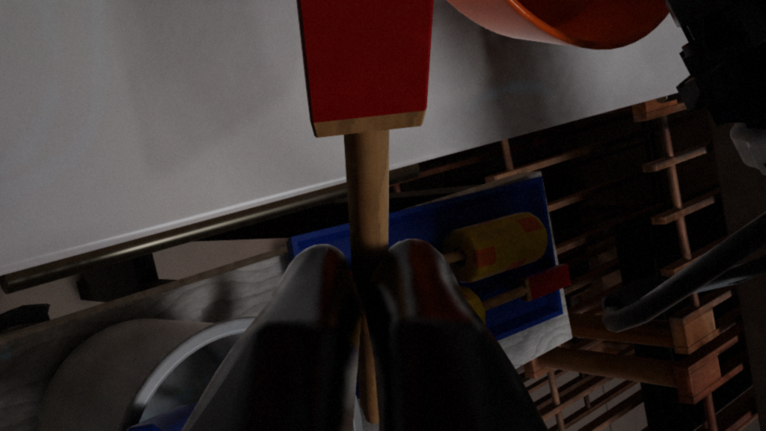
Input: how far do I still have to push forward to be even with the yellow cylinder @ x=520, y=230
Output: About 251 millimeters
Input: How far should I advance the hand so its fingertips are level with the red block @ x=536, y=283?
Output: About 251 millimeters
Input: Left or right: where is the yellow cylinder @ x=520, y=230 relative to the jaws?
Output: Right
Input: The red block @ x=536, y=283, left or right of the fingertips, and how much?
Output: Right 85 millimeters
